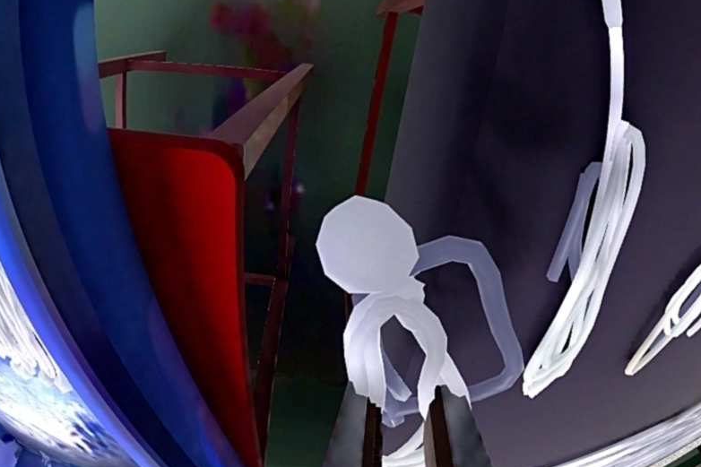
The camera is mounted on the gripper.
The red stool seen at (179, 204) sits 0.13 m from the gripper's fingertips.
